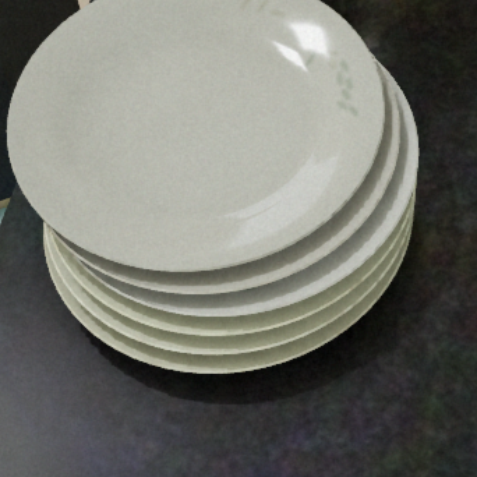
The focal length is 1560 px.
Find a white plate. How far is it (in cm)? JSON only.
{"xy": [182, 147], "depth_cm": 83.4}
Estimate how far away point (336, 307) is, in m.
0.799
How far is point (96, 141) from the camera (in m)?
0.835
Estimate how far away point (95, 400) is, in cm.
79.8
